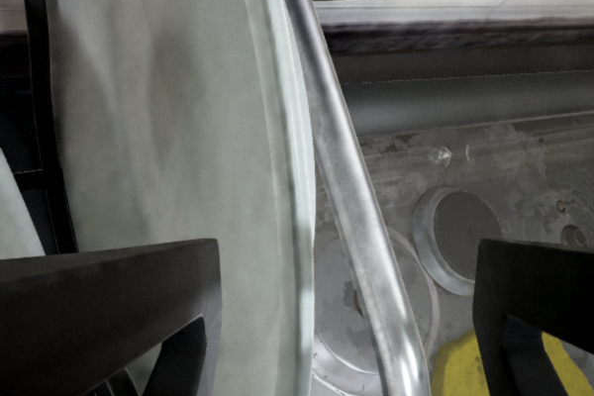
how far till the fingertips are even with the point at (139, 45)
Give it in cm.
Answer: 14.4 centimetres along the approach axis.
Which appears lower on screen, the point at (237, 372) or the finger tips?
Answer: The point at (237, 372) is lower in the photo.
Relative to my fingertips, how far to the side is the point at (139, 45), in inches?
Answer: 2.7 inches to the left, roughly.
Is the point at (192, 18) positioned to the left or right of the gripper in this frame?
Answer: Left.
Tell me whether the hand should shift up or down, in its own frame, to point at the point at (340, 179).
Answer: Move the gripper down.
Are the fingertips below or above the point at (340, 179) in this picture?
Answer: In the picture, the fingertips are below the point at (340, 179).
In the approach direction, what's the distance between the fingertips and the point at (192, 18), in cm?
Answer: That'd be 9.4 centimetres.
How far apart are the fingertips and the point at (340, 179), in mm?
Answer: The gap is 107 millimetres.
